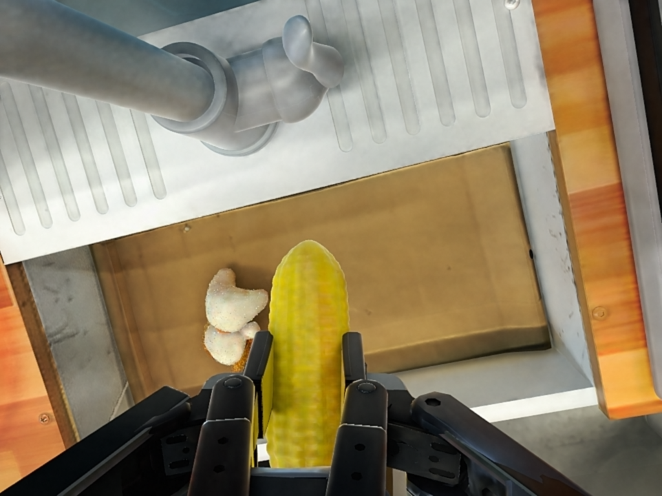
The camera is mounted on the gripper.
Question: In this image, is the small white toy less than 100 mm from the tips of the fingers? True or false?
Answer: False

